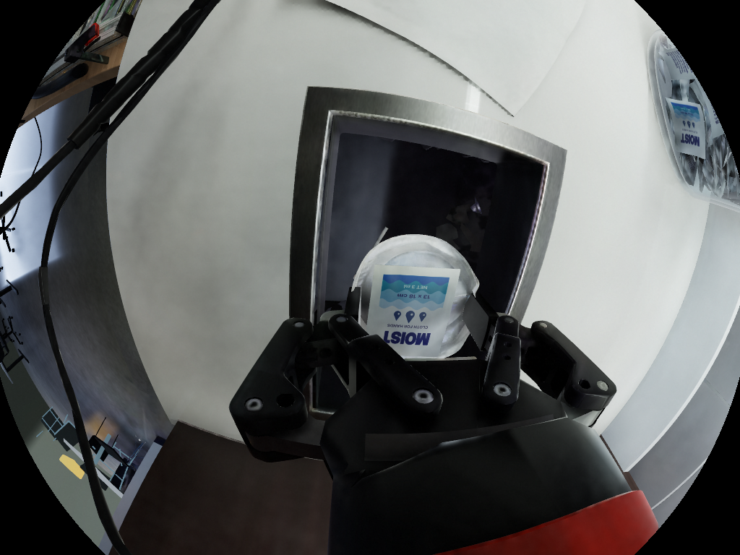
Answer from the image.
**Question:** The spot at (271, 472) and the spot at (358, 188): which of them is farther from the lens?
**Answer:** the spot at (358, 188)

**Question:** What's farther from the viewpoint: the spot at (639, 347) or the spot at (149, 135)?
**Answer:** the spot at (639, 347)

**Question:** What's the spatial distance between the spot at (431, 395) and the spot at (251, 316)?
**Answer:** 16.9 centimeters

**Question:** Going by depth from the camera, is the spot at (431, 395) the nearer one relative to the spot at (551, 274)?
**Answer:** yes

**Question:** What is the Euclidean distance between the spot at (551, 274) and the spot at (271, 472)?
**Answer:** 36.0 centimeters

